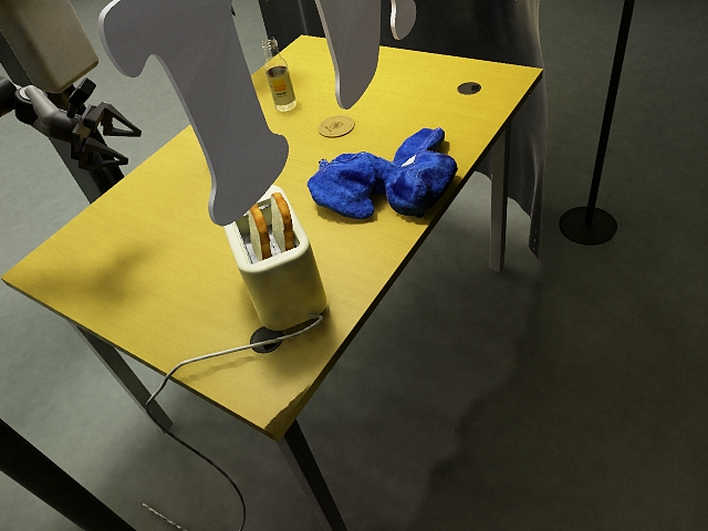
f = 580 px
Query: Give me the range from the camera to the brown cork coaster at (343, 123).
A) 0.76 meters
B) 0.39 meters
C) 1.48 meters
D) 0.20 meters
Result: C
Query: Give me the range from the camera to the clear bottle at (276, 75).
A) 2.16 meters
B) 0.71 meters
C) 1.03 meters
D) 1.49 meters
Result: D
Query: Give me the range from the camera to the spot at pixel (599, 237).
A) 3.62 meters
B) 6.33 meters
C) 2.06 meters
Result: C
Query: Give me the range from the camera to the blue towel at (353, 184).
A) 1.21 meters
B) 0.56 meters
Result: A
Query: Give me the range from the camera to the toast slice at (280, 209).
A) 0.48 meters
B) 1.93 meters
C) 0.96 meters
Result: C
